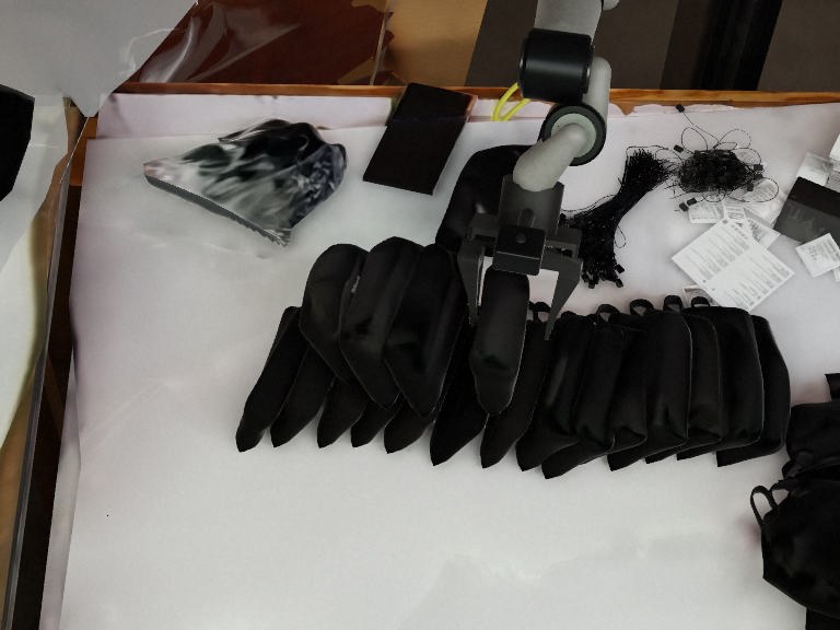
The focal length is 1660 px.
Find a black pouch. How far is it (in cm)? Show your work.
Position in the image: (503, 335)
Opposite edges: (474, 337), (523, 346)
Apparent size = √((523 - 474)² + (346 - 337)²) = 50 px
Real size ≈ 4.6 cm
Distance from the camera = focal length · real size / apparent size = 1660 · 4.6 / 50 = 152.7 cm
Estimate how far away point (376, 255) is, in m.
1.586
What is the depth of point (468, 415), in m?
1.576
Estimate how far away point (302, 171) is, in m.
1.776
